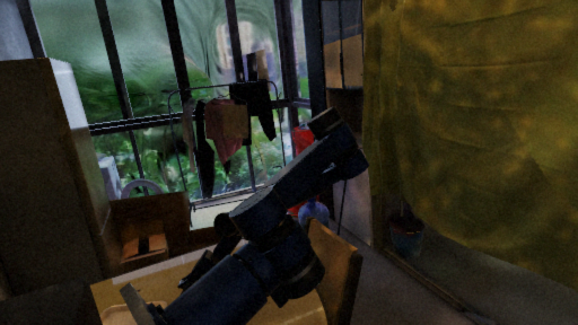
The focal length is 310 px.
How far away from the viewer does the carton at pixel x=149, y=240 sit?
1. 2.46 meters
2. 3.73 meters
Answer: 1. 2.46 meters
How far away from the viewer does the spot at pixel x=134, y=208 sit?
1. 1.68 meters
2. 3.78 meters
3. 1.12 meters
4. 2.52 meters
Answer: 4. 2.52 meters
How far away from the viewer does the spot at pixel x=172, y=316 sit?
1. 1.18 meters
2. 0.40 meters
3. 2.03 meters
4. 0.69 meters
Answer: 2. 0.40 meters
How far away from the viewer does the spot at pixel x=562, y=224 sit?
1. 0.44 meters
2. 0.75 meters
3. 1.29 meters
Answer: 3. 1.29 meters
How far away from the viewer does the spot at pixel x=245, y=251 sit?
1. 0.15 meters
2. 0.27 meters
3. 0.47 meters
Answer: 3. 0.47 meters
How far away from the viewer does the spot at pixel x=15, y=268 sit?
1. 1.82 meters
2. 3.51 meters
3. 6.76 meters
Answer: 1. 1.82 meters
